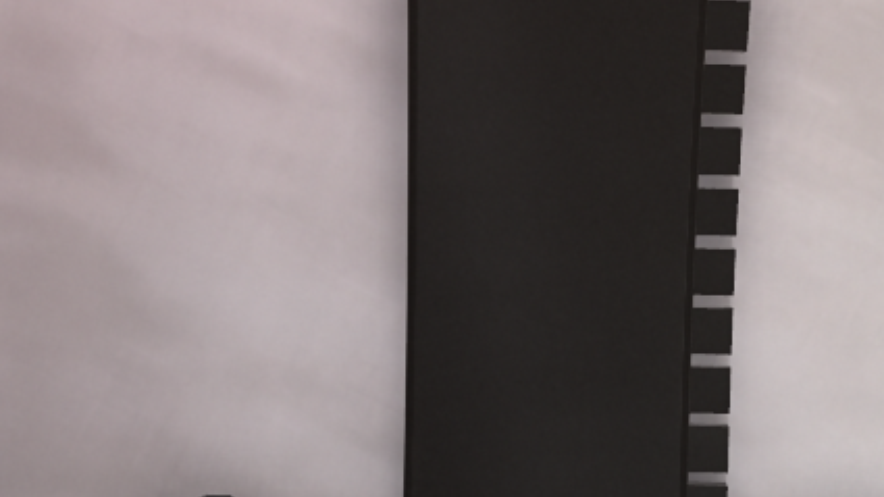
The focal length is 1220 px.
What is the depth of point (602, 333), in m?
0.125
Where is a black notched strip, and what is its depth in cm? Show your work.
Location: (525, 383)
Endpoints: (405, 310), (731, 314)
Apparent span = √((731 − 405)² + (314 − 310)²) = 326 px
Physical span ≈ 3.3 cm
Distance = focal length × physical span ÷ apparent span = 1220 × 3.3 ÷ 326 = 12.3 cm
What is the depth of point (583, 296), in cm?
12.4
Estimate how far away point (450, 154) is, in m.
0.122
